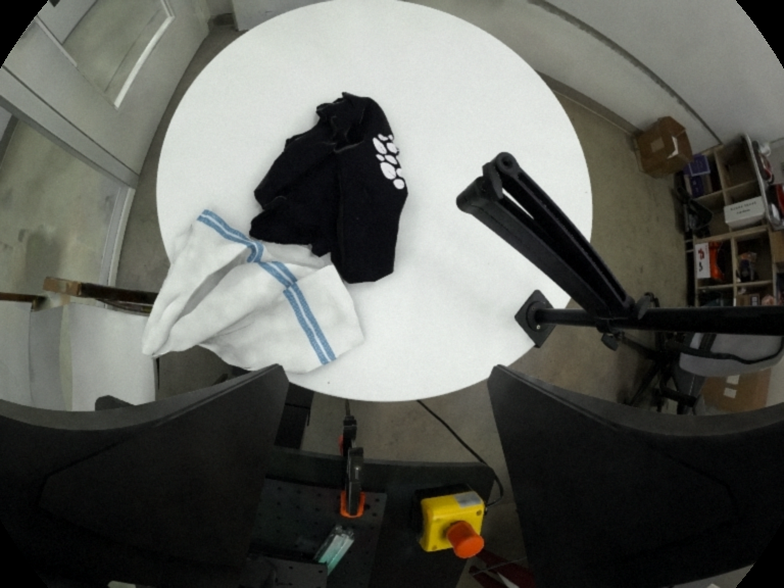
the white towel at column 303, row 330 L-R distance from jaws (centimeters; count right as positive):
-12.9
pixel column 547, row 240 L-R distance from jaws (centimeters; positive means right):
+17.0
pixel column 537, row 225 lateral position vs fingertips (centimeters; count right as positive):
+15.4
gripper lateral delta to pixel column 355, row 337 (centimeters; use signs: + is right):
-5.3
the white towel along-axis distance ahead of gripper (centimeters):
24.2
